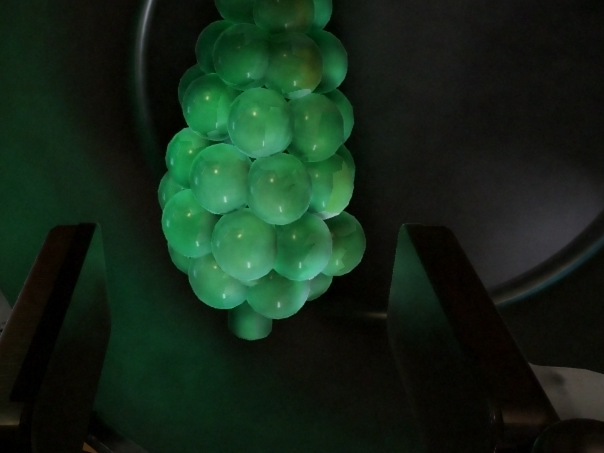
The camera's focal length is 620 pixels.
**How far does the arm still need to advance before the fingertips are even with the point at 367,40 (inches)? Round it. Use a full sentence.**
Along the gripper's pointing direction, the point at 367,40 lies ahead of the fingertips by 2 in.

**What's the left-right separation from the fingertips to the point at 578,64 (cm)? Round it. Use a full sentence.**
Taken left-right from the claw, the point at 578,64 is located 6 cm to the right.

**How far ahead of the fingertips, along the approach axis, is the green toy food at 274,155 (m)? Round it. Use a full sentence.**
Along the gripper's pointing direction, the green toy food at 274,155 lies ahead of the fingertips by 0.02 m.

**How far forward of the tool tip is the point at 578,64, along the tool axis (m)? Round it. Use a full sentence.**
The along-axis distance from the fingertips to the point at 578,64 works out to 0.03 m.

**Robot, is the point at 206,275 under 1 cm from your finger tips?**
nope

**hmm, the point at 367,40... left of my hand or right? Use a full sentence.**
To grasp the point at 367,40, the jaws have to slide right.

